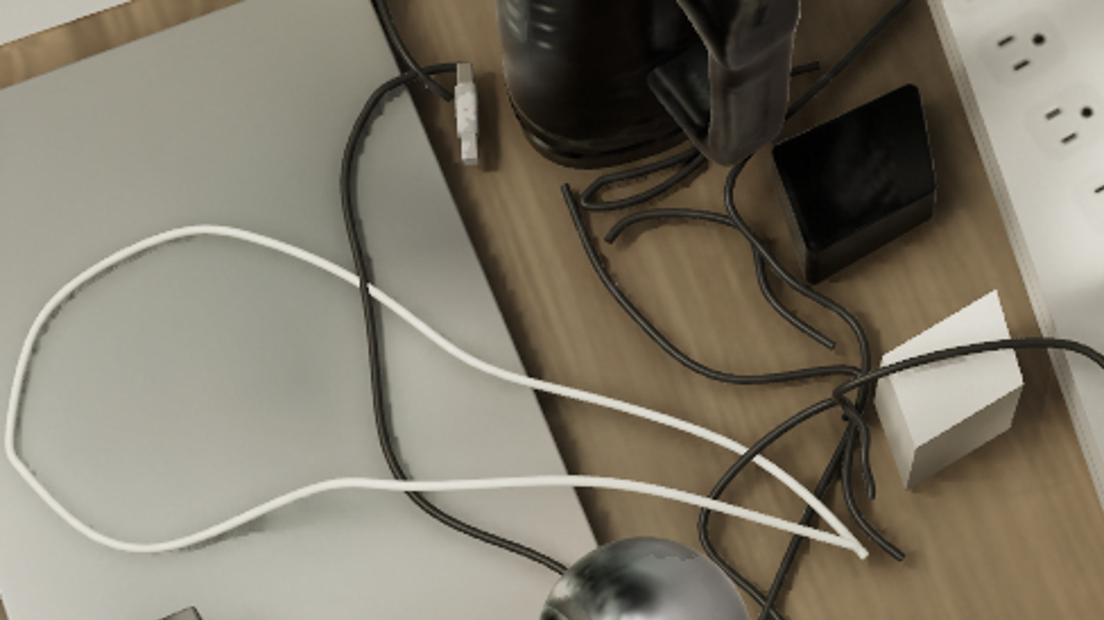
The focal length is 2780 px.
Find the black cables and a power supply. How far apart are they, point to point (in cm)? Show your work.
Black cables: pixel (763, 252), depth ≈ 112.7 cm
Power supply: pixel (860, 179), depth ≈ 112.0 cm
Offset in the image plane ≈ 4.9 cm
Depth offset = 112.7 − 112.0 = 0.7 cm
Distance = √(offset in the image plane² + depth offset²) = √(4.9² + 0.7²) = 4.9 cm
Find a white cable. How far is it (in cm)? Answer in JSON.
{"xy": [559, 480], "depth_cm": 104.0}
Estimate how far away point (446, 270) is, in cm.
112.3
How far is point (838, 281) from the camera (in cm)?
114.1
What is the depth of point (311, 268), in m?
1.12
